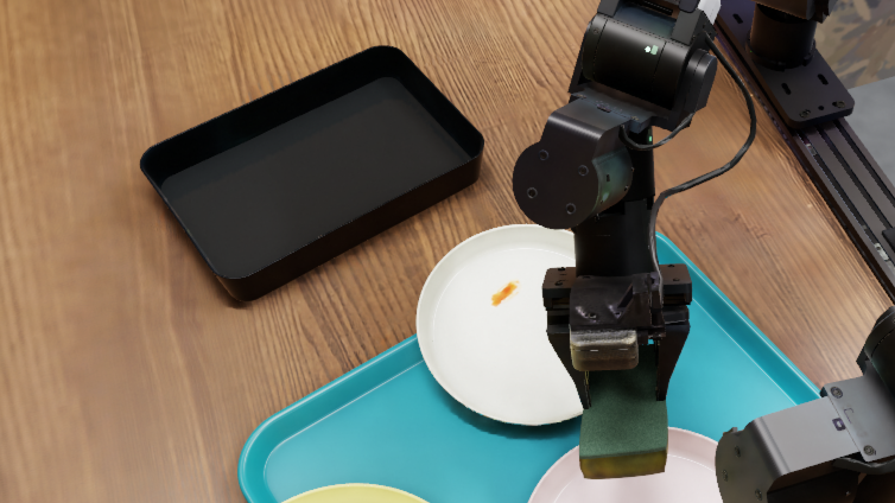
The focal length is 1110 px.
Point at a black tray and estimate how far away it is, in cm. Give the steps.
Position in the image: (279, 196)
Opposite edges: (186, 232), (444, 94)
Apparent size = √((444 − 186)² + (232 − 94)²) = 293 px
Real size ≈ 26.7 cm
Distance = focal length × real size ÷ apparent size = 1110 × 26.7 ÷ 293 = 101.2 cm
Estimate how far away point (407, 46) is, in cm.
115.6
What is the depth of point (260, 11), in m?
1.185
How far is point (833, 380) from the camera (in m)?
0.917
